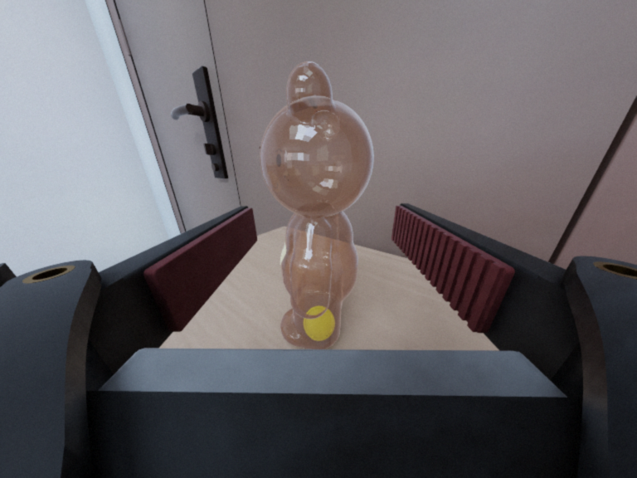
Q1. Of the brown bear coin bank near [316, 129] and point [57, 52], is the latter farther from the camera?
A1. Yes

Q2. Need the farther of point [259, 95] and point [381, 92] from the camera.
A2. Point [259, 95]

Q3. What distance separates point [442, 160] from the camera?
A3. 9.3 inches

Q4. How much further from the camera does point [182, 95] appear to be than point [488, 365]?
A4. 22.7 inches

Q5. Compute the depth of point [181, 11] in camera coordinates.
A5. 18.4 inches

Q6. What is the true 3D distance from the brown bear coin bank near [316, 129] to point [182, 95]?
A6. 31.3 inches

